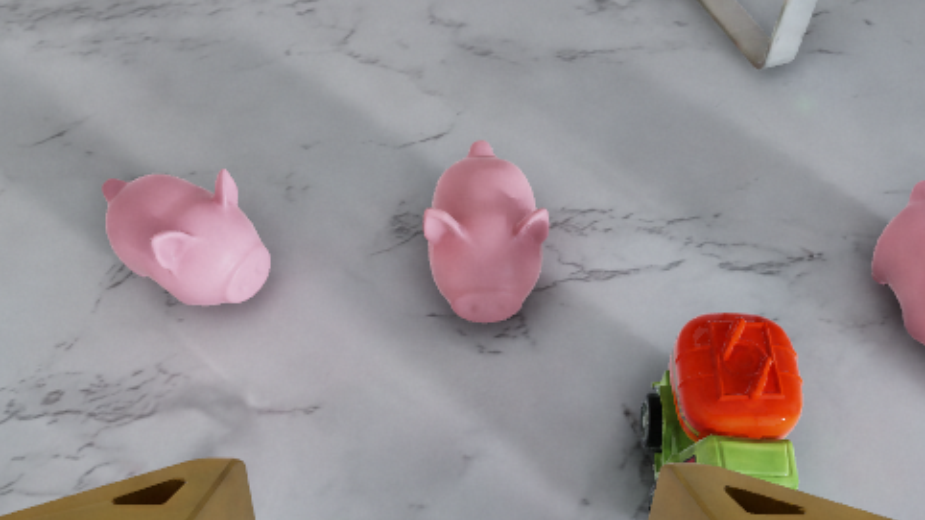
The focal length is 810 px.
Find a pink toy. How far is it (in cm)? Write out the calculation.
Pixel: (183, 219)
Edges: (111, 246), (256, 233)
Size in the image = √((256 − 111)² + (246 − 233)²) = 146 px
Real size ≈ 4.1 cm
Distance from the camera = focal length × real size / size in the image = 810 × 4.1 / 146 = 22.7 cm
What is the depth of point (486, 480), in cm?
19.9
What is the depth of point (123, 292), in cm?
23.8
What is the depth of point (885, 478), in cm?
19.4
